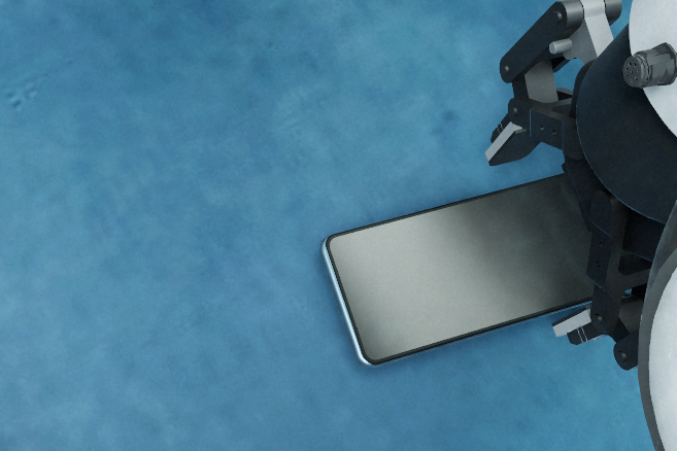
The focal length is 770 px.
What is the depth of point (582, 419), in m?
0.393
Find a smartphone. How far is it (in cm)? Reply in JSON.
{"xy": [418, 267], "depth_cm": 39.6}
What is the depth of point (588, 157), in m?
0.261
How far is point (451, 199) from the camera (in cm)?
41.8
